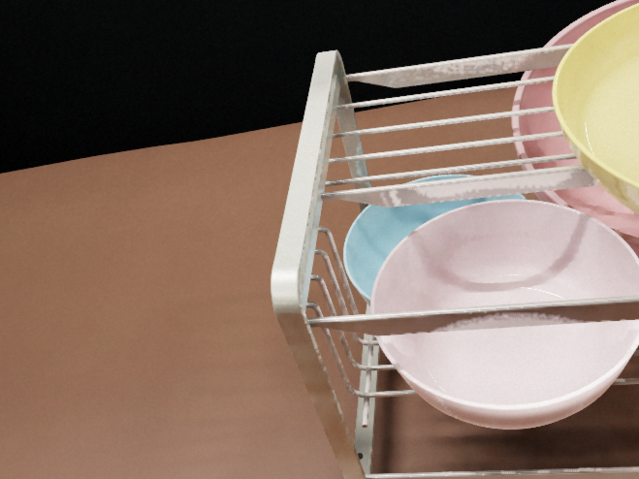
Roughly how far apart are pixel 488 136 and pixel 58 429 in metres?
0.413

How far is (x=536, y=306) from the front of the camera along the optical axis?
0.243m

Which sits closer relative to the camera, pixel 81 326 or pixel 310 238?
pixel 310 238

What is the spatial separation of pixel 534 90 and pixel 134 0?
14.64 inches

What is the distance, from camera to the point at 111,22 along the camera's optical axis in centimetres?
62.9

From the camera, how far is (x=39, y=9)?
0.621 metres

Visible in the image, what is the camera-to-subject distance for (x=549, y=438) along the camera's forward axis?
1.250 ft

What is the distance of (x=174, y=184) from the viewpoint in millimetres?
657

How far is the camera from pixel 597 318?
24.3 centimetres

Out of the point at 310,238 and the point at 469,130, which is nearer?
the point at 310,238

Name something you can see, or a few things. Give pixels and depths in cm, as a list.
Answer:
- white dish rack [289,274]: 25.6 cm

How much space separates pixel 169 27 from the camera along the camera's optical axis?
625 mm

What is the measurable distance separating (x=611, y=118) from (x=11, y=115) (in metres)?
0.587

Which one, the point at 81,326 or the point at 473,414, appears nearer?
the point at 473,414

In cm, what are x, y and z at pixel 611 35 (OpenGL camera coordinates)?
(14.1, 9.9, -32.8)

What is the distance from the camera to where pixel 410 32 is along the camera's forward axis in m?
0.614

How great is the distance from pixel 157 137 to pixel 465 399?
0.493 metres

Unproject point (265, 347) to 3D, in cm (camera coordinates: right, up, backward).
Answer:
(-3.8, -7.7, -48.4)
